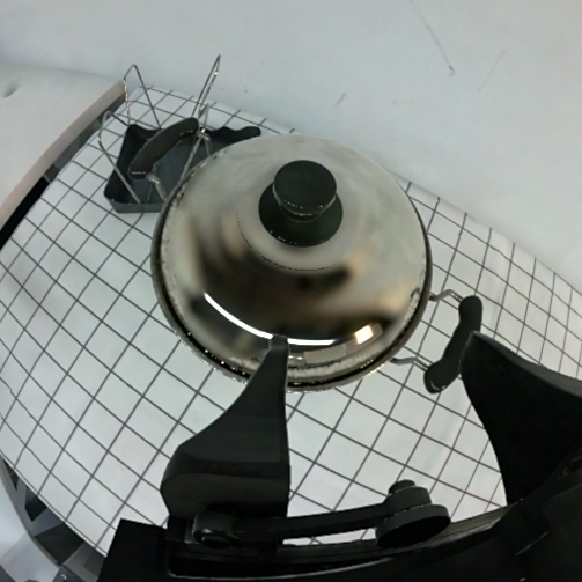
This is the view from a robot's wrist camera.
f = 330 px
Depth check: which is nearer the camera, the silver pot lid at 233,245 or the black rack at 125,190?
the silver pot lid
Depth check: which is nearer the camera, pixel 461,206 or pixel 34,288?
pixel 34,288
Depth check: which is nearer the camera, pixel 429,201 or pixel 122,439?
pixel 122,439
Depth check: which is nearer the camera, pixel 410,252 or pixel 462,193?
pixel 410,252
Quick sanity check: pixel 494,197 more than 300 millimeters out from the camera? True or false?
true
If you measured straight from the silver pot lid at 233,245 to pixel 461,206 with a ruler, what would you get?
375 millimeters
How far is it from the black rack at 125,190 over to pixel 429,201?
426 millimeters
how far between pixel 494,197 and pixel 122,439
544 millimeters
